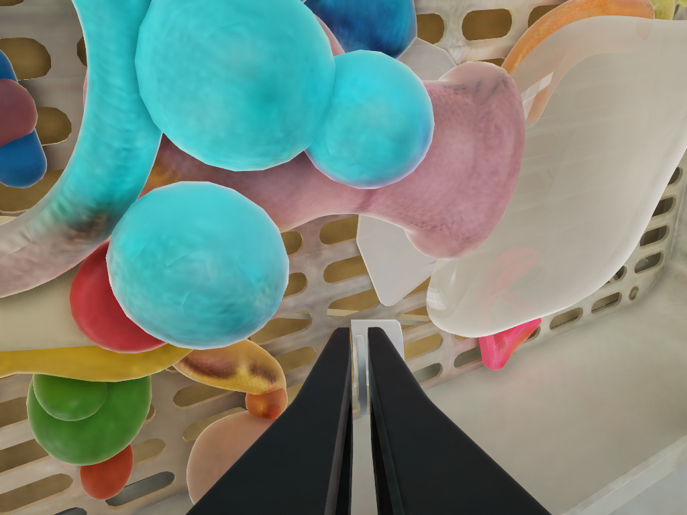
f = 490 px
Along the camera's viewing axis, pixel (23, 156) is 106 mm out.
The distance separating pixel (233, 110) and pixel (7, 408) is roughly 160 mm.
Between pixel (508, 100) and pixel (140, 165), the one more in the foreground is pixel (140, 165).
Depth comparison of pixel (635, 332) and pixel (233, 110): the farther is pixel (635, 332).
